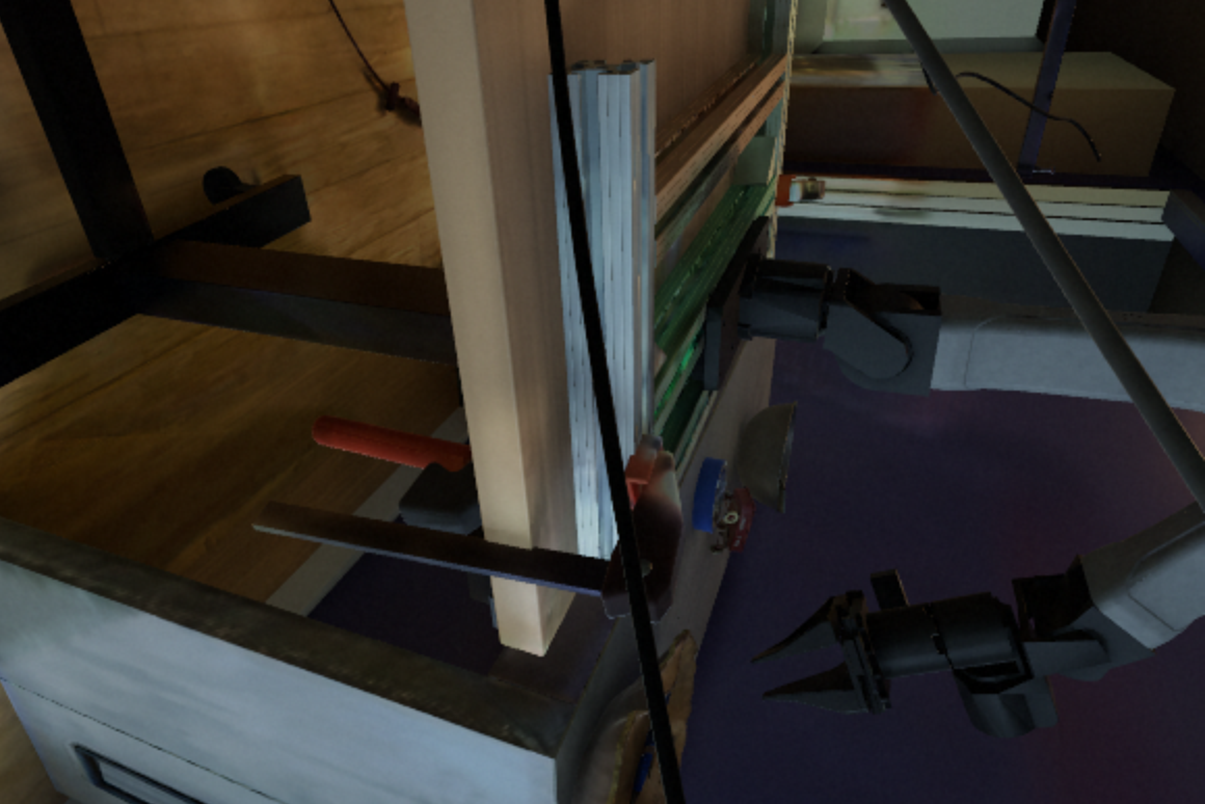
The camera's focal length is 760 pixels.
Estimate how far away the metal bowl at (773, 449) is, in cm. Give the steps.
Physical span ≈ 16.2 cm
Edges: (756, 500), (772, 405)
Apparent span = √((772 − 756)² + (500 − 405)²) = 96 px
Distance from the camera = focal length × physical span ÷ apparent span = 760 × 16.2 ÷ 96 = 128.2 cm
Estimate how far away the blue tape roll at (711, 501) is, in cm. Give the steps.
Physical span ≈ 9.3 cm
Edges: (702, 531), (716, 459)
Apparent span = √((716 − 702)² + (531 − 459)²) = 73 px
Distance from the camera = focal length × physical span ÷ apparent span = 760 × 9.3 ÷ 73 = 96.8 cm
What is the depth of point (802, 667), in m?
1.202
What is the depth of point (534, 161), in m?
0.326
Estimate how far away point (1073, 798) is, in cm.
99.6
